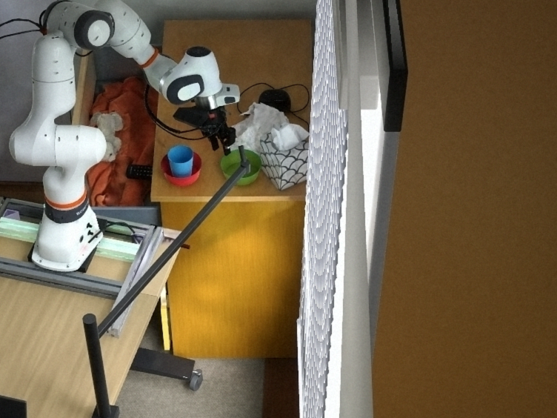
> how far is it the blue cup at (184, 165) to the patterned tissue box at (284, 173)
About 1.0 feet.
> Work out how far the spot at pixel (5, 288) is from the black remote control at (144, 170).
About 2.4 feet.
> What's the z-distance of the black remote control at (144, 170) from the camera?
About 14.8 feet.
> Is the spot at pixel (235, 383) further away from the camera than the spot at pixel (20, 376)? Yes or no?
Yes.
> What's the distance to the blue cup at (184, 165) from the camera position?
About 13.7 feet.
